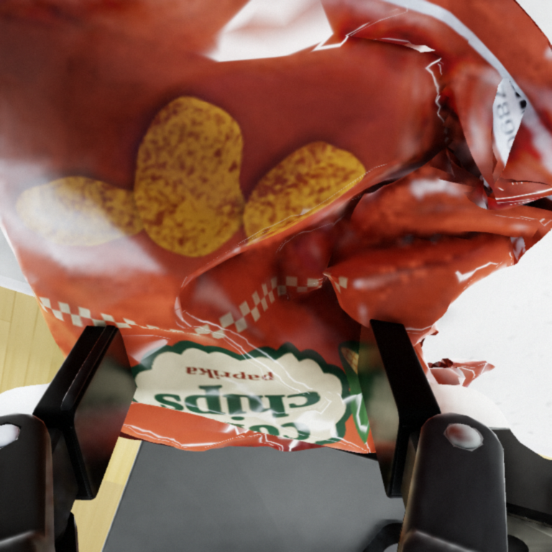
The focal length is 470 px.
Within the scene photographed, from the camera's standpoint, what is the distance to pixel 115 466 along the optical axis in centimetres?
144.4

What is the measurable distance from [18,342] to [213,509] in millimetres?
1129

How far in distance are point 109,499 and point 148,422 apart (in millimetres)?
1610

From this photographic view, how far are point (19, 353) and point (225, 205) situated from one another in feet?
4.419

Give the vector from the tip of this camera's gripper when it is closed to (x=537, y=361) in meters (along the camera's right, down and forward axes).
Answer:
(0.095, 0.016, 0.042)

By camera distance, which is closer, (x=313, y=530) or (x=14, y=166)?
(x=14, y=166)

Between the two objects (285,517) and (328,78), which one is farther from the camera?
(285,517)

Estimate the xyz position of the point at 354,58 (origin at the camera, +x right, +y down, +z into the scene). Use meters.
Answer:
(0.013, -0.037, 0.081)

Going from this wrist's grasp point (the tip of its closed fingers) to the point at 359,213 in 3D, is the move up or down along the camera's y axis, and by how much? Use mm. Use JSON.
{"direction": "up", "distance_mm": 27}

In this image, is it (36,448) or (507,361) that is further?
(507,361)

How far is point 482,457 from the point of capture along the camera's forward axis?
67 mm

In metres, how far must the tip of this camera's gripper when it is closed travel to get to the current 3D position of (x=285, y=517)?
0.212

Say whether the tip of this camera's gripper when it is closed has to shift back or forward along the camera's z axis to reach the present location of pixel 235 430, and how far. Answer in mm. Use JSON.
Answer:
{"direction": "forward", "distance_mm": 27}

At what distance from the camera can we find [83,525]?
5.193ft

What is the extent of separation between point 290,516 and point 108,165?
26.1 centimetres

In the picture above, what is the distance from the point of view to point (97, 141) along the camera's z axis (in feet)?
0.274

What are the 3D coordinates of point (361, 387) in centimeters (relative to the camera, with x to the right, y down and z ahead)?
(2.0, 2.6, 11.3)

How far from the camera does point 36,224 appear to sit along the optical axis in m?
0.091

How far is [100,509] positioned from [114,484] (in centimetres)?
13.9

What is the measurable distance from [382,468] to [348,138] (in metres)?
0.063

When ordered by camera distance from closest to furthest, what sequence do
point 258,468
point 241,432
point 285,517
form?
1. point 241,432
2. point 258,468
3. point 285,517

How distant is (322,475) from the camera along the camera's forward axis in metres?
0.265

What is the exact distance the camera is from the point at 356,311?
0.105 meters

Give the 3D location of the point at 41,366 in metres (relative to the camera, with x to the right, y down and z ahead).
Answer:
(-0.623, 0.241, 1.259)

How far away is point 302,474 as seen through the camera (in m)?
0.265

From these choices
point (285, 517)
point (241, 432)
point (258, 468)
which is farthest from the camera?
point (285, 517)

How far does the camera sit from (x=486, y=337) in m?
0.155
